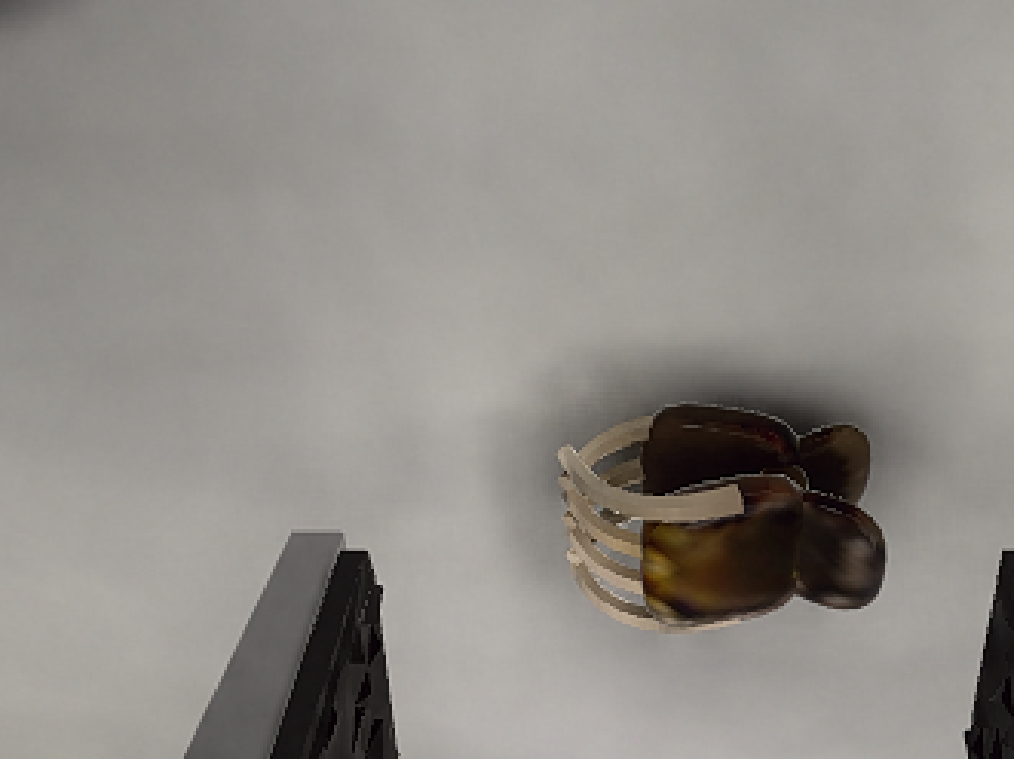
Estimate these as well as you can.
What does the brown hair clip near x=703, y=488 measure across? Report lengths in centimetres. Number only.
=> 2.7
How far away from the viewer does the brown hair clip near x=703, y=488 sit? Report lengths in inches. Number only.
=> 4.3
